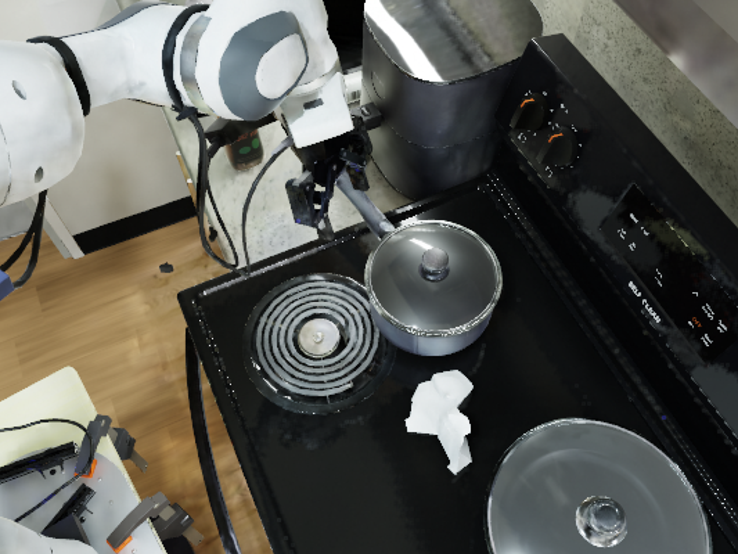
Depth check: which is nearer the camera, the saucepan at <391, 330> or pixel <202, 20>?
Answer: pixel <202, 20>
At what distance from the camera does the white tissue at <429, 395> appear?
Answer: 101.2 cm
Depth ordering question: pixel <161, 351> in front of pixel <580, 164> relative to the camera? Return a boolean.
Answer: false
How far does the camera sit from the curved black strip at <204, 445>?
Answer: 105.0 cm
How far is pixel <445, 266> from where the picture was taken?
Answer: 96.4 cm
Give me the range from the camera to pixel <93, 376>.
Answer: 204.4 cm
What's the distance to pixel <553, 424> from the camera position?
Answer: 91.1 cm
